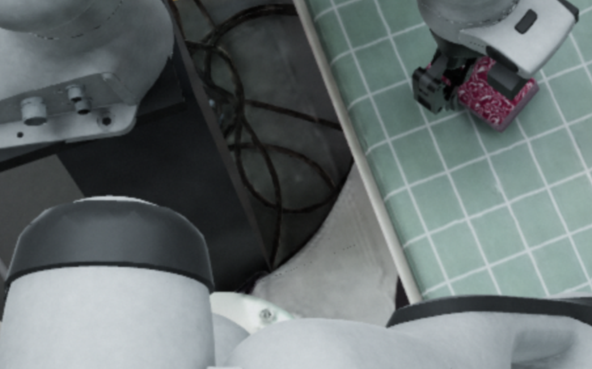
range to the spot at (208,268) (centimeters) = 96.7
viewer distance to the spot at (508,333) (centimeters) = 109.5
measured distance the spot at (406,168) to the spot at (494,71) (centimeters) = 20.5
